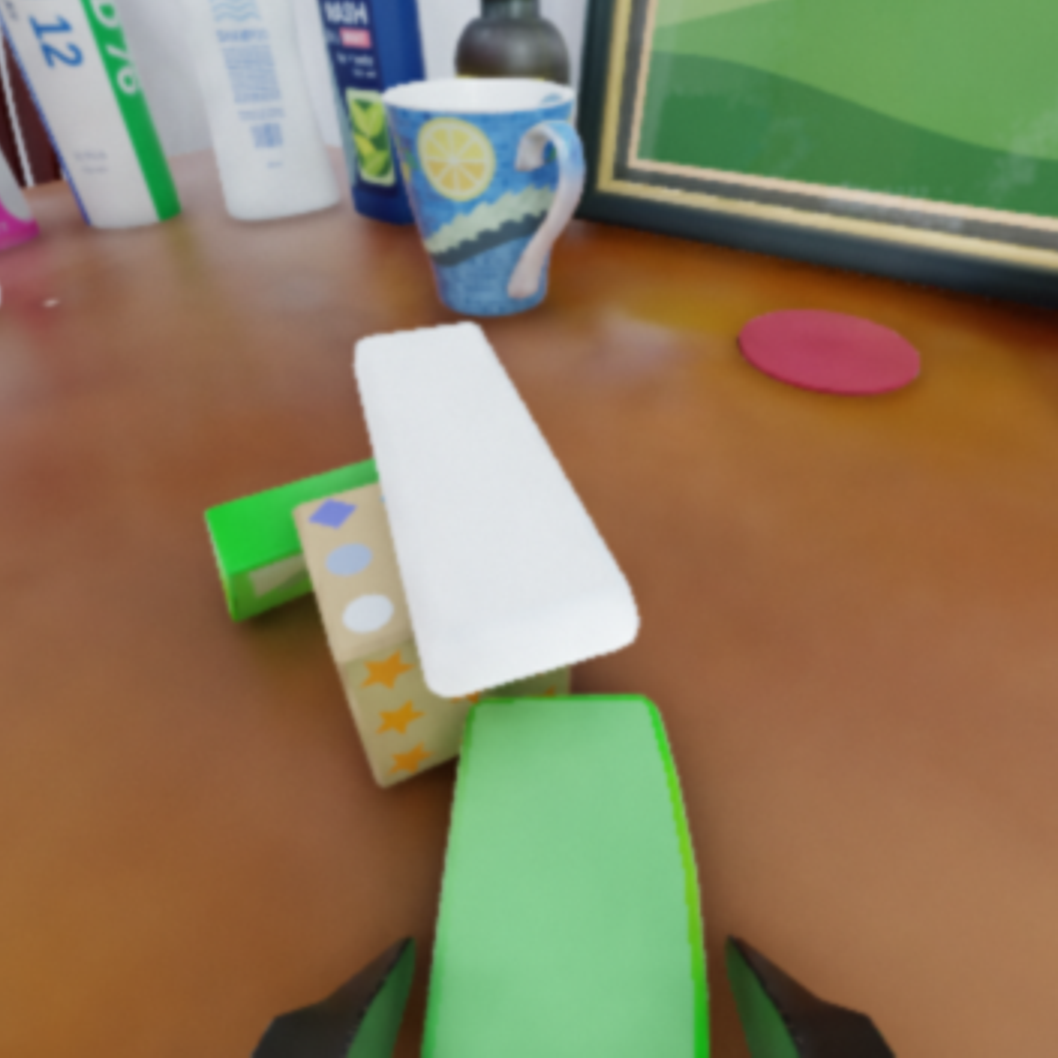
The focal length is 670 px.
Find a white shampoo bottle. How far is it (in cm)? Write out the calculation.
Position in the image: (247, 37)
Endpoints: (195, 67), (299, 45)
Size in pixels = √((299 - 195)² + (67 - 45)²) = 106 px
Real size ≈ 7.0 cm
Depth = focal length × real size / size in pixels = 670 × 7.0 / 106 = 44.2 cm
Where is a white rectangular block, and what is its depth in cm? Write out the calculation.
Position in the image: (509, 527)
Endpoints: (391, 522), (567, 478)
Size in pixels = √((567 - 391)² + (522 - 478)²) = 181 px
Real size ≈ 4.1 cm
Depth = focal length × real size / size in pixels = 670 × 4.1 / 181 = 15.2 cm
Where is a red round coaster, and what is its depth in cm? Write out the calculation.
Position in the image: (798, 338)
Endpoints: (736, 337), (919, 367)
Size in pixels = √((919 - 736)² + (367 - 337)²) = 185 px
Real size ≈ 8.8 cm
Depth = focal length × real size / size in pixels = 670 × 8.8 / 185 = 31.9 cm
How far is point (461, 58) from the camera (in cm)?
40.3
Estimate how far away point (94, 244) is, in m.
0.46
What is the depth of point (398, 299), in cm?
39.3
